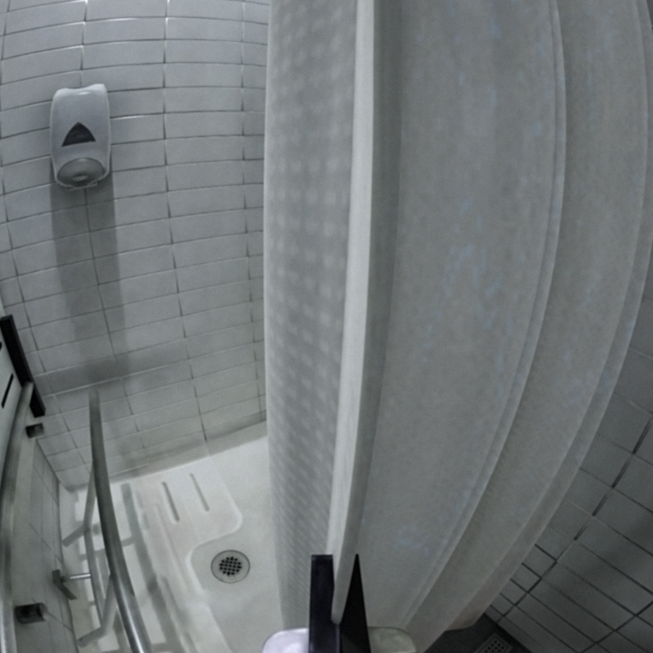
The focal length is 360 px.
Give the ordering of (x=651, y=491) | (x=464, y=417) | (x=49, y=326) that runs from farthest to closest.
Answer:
(x=49, y=326)
(x=651, y=491)
(x=464, y=417)

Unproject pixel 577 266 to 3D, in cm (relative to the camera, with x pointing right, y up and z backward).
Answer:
(17.3, 4.0, -20.4)

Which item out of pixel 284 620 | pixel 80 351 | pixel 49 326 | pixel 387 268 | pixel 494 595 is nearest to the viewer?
pixel 387 268

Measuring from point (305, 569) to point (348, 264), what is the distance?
176 millimetres

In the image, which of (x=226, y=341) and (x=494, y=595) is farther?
(x=226, y=341)

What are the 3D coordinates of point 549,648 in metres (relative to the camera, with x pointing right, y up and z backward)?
(0.546, -0.776, -0.501)

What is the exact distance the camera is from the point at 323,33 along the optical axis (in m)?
0.083

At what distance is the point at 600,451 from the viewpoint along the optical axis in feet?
1.412

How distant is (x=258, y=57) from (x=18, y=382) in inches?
44.35

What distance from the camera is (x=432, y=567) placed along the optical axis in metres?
0.231

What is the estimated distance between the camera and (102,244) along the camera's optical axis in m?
0.813

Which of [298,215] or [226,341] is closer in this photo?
[298,215]

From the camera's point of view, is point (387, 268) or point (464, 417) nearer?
point (387, 268)

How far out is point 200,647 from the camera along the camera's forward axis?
0.607m

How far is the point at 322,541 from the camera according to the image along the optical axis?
0.146 metres

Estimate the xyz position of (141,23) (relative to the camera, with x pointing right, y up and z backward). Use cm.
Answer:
(-48.2, 80.4, -62.1)

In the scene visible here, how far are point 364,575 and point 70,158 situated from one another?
2.946 feet

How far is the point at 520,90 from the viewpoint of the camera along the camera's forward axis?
101 mm

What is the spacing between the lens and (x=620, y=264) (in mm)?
195

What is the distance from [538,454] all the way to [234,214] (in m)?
0.969

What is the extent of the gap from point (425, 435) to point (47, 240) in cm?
98.7

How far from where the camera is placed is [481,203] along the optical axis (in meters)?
0.123

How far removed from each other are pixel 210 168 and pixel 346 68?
3.162 ft
